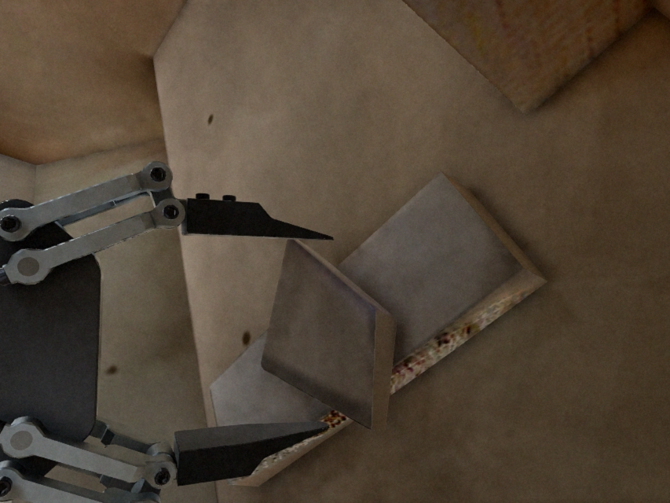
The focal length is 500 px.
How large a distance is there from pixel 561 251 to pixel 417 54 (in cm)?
12.6

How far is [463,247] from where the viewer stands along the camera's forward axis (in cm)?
17.9

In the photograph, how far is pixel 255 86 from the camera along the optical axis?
0.353 metres

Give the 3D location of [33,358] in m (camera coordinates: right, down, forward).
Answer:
(-0.094, 0.034, 0.155)

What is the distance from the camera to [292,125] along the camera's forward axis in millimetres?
308

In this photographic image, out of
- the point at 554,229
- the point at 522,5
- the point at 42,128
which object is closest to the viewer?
the point at 522,5

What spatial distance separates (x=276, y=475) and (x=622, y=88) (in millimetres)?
225

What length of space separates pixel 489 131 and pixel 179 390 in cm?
34.0

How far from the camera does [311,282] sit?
8.20 inches

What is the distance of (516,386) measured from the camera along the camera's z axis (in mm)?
173

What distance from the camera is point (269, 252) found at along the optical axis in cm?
29.6

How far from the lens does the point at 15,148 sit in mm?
560

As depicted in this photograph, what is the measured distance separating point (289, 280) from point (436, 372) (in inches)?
2.88

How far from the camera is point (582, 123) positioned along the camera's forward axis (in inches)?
6.98

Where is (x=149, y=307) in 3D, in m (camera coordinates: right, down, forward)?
(-0.177, 0.054, 0.472)

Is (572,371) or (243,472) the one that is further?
(243,472)

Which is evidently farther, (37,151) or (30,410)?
(37,151)

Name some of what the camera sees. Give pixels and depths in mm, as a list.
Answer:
- wooden block (309,337): 204 mm
